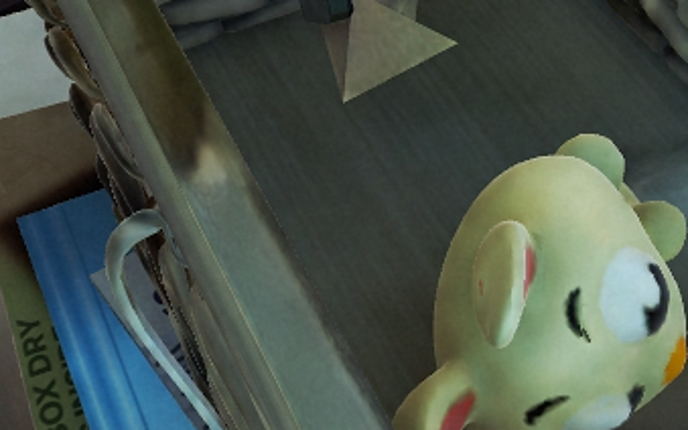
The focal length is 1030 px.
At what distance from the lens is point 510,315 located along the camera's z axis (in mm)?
154

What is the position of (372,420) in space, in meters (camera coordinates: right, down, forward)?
(0.004, 0.028, 0.142)

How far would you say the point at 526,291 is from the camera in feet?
0.607

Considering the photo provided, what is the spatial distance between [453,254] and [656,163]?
4.93 inches

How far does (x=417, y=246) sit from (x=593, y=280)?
110 mm

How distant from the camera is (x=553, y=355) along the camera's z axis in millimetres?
189

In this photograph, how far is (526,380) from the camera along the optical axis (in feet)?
0.628

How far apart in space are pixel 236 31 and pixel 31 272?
102 mm

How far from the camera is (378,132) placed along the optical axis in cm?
32.3

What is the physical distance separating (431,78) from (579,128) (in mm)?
52

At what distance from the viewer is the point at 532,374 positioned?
190 mm

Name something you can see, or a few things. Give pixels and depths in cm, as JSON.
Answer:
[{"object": "pale yellow toy animal", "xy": [553, 291], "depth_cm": 19.0}]

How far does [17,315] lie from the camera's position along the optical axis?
0.302 meters

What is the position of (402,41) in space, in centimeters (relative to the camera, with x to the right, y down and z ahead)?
(1.4, -4.0, 23.5)

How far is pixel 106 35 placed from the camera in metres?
0.188
